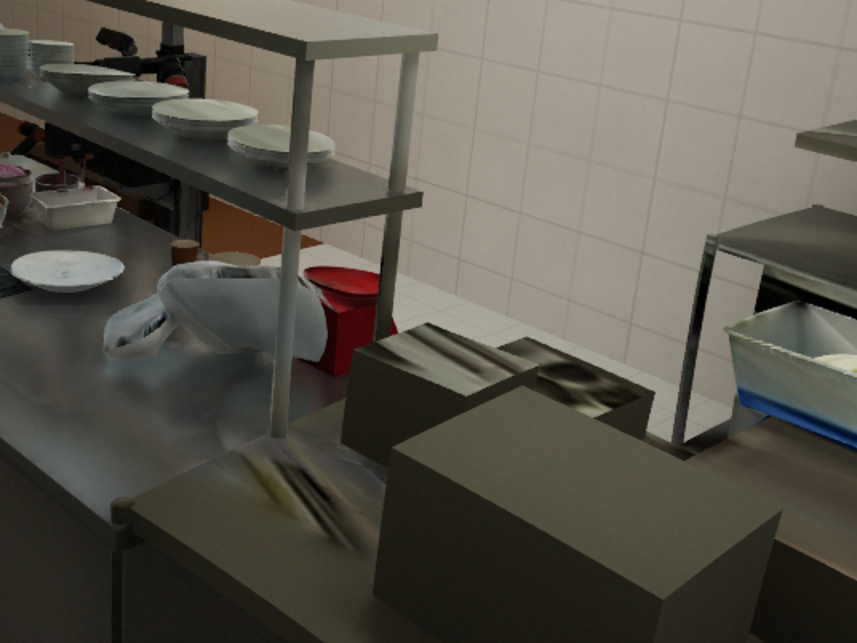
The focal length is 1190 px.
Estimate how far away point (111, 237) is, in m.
3.211
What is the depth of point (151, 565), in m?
1.945
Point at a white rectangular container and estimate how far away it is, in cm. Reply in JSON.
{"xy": [51, 215], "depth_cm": 320.5}
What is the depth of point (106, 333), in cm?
251.8
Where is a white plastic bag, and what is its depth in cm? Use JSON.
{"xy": [197, 293], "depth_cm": 243.5}
